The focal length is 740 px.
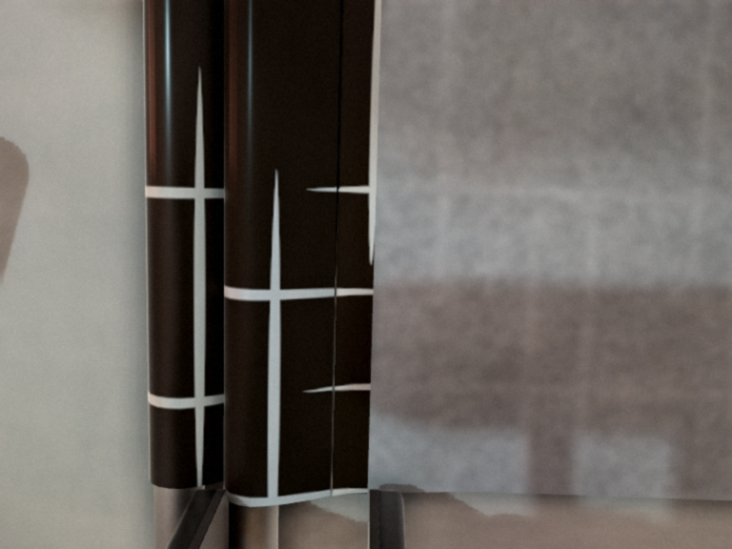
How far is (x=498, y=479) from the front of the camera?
0.538ft

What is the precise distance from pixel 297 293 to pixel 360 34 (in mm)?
54

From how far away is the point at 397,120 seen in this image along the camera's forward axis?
152mm

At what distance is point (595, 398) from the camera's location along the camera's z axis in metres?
0.16

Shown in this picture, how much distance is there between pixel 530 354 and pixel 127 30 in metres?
0.11

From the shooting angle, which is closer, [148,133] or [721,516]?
[148,133]

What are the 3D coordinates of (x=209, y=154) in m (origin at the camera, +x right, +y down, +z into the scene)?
(-0.032, -0.024, 0.150)

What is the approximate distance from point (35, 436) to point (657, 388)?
140 mm

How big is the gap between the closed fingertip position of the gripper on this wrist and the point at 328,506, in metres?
0.01

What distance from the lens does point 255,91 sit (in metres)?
0.14

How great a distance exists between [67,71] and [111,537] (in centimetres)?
10.7

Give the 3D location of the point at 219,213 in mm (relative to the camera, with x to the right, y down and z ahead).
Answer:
(-30, -13, 153)

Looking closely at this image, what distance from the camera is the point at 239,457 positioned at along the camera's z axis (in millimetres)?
153

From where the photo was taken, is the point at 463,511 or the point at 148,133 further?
the point at 463,511

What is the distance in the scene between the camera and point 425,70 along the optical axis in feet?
0.49

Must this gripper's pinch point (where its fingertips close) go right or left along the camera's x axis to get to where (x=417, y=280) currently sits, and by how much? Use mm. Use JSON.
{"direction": "right", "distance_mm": 26}

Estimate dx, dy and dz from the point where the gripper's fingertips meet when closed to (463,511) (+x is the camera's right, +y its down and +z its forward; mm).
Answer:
(37, -1, 11)

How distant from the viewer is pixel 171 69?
14.5cm

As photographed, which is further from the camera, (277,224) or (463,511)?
(463,511)

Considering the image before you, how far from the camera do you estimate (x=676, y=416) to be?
0.528 feet

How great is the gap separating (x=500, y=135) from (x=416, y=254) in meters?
0.03

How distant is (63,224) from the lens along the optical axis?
6.42 inches

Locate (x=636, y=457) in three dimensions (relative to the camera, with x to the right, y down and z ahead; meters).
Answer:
(0.060, 0.040, 0.162)
